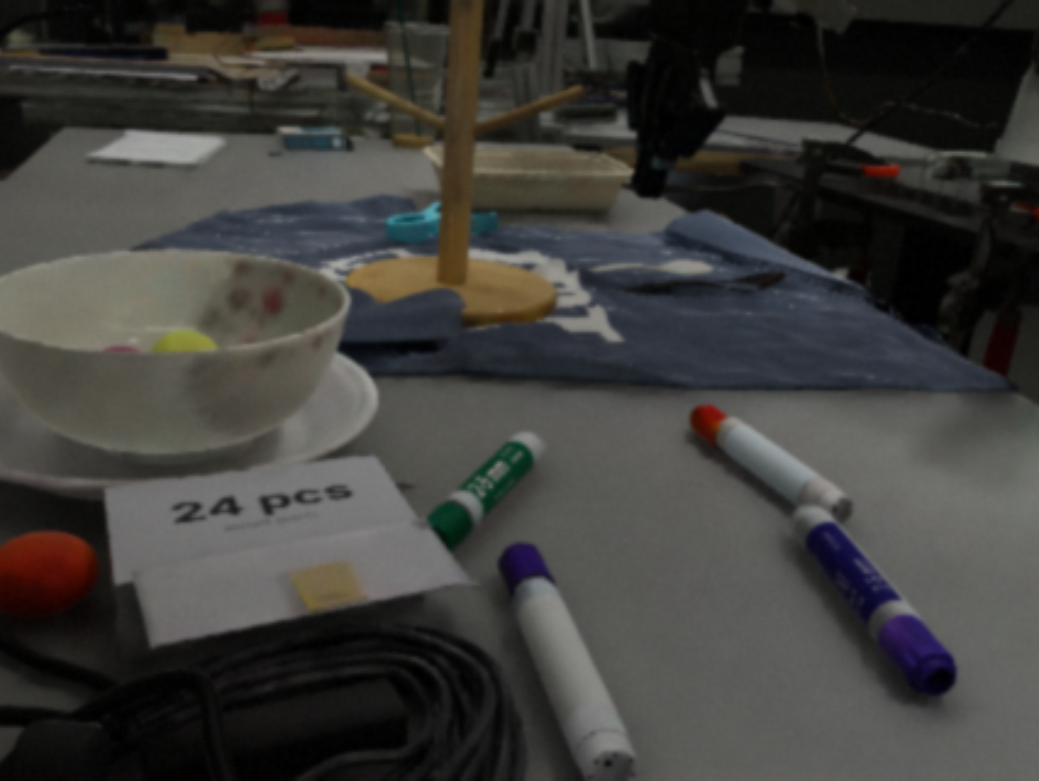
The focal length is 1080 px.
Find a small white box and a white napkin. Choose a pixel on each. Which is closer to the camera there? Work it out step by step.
Small white box: at (164, 572), depth: about 37.1 cm
White napkin: at (162, 150), depth: about 138.6 cm
Compare the depths: 37.1 < 138.6
Closer: small white box
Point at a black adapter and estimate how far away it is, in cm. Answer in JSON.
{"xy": [210, 730], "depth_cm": 29.8}
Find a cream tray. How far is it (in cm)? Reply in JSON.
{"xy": [493, 184], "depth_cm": 114.2}
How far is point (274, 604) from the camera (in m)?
0.367
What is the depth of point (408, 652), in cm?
38.3
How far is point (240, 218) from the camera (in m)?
1.018
